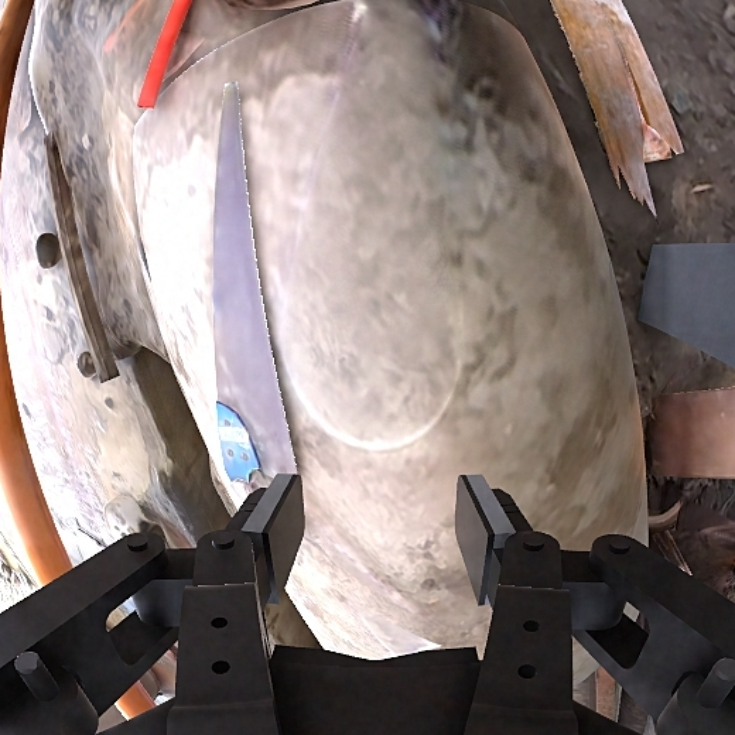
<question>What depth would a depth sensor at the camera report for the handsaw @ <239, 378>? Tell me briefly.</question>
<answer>0.391 m, roughly.</answer>
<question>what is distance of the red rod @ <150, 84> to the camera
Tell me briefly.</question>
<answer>I'd estimate 0.315 m.</answer>
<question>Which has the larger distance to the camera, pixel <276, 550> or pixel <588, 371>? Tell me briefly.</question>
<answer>That's pixel <588, 371>.</answer>
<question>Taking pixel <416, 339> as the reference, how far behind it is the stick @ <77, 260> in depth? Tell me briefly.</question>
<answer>My estimate is 0.224 m.</answer>
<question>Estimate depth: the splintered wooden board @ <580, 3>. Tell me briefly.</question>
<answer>That's 0.433 m.</answer>
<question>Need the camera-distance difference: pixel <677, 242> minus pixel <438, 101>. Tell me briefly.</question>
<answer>Looks like 0.256 m.</answer>
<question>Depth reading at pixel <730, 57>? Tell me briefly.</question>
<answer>Pixel <730, 57> sits about 0.341 m away.</answer>
